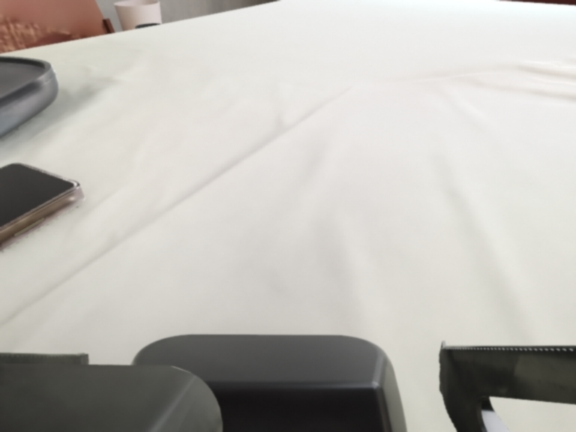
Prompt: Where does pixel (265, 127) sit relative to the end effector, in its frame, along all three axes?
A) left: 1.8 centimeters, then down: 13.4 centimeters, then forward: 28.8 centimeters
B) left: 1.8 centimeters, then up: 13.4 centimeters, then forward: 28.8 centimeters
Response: B) left: 1.8 centimeters, then up: 13.4 centimeters, then forward: 28.8 centimeters

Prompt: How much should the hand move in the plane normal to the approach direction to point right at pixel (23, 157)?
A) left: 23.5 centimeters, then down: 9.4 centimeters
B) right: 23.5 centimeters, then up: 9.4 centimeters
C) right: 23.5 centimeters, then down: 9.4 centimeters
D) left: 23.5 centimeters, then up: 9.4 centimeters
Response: D) left: 23.5 centimeters, then up: 9.4 centimeters

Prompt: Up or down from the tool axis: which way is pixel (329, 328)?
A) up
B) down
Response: B) down

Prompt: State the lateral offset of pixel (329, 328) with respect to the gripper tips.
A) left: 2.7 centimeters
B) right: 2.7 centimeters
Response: B) right: 2.7 centimeters

